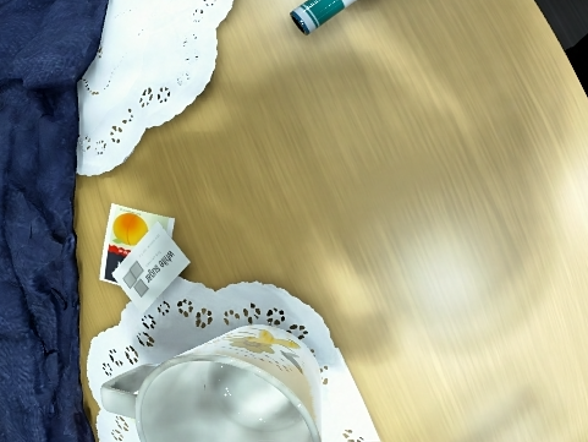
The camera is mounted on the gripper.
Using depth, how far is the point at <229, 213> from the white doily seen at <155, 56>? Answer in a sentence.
Measured point to point, the point at <229, 213> and the white doily seen at <155, 56> are 13.0 cm apart.
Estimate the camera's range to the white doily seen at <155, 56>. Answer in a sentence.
The distance from the camera to the white doily seen at <155, 56> is 26.4 cm.
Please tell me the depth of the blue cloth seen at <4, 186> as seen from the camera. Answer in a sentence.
Along the camera's viewing axis, the blue cloth seen at <4, 186> is 24.7 cm out.
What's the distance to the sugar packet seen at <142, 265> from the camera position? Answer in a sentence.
In camera coordinates, the sugar packet seen at <142, 265> has a depth of 26.3 cm.
